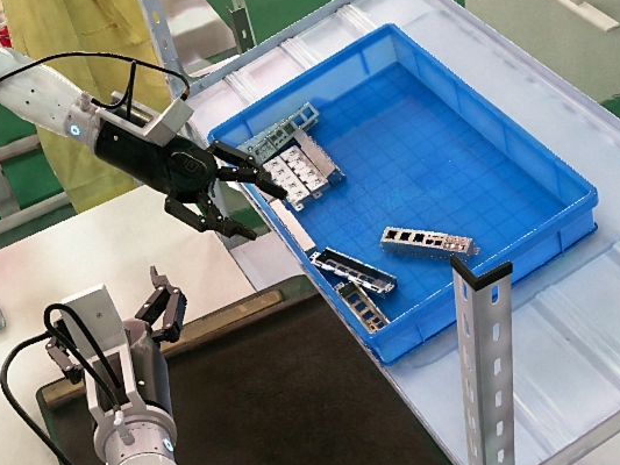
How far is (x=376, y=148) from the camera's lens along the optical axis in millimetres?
1581

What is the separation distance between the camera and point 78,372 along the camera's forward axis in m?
1.035

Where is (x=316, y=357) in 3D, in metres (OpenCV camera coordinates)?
(0.011, 0.204, 1.675)

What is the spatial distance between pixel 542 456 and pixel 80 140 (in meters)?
0.694

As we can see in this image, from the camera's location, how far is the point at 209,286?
6.233 ft

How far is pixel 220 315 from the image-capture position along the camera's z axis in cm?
177.1

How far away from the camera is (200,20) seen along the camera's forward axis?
10.345ft

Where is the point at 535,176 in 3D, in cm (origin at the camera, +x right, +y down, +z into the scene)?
(31.2, -7.8, 142.8)

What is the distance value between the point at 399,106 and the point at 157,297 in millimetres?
682

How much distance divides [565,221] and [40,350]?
101.4 centimetres

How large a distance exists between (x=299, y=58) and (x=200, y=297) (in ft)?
1.525

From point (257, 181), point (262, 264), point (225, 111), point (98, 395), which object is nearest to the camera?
point (98, 395)

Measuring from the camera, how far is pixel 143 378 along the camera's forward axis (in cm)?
95.8

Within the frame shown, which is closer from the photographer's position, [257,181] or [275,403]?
[257,181]

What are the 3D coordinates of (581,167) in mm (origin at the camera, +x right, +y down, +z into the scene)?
(375, -89, 1429)

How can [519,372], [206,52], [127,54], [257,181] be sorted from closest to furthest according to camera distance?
[519,372] → [257,181] → [127,54] → [206,52]

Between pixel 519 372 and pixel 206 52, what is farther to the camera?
pixel 206 52

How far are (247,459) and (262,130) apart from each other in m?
0.519

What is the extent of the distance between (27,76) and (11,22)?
85.3 cm

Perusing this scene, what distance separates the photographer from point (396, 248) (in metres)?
1.417

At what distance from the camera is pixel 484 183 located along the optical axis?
57.54 inches

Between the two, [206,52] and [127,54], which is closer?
[127,54]

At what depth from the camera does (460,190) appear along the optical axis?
4.813 feet
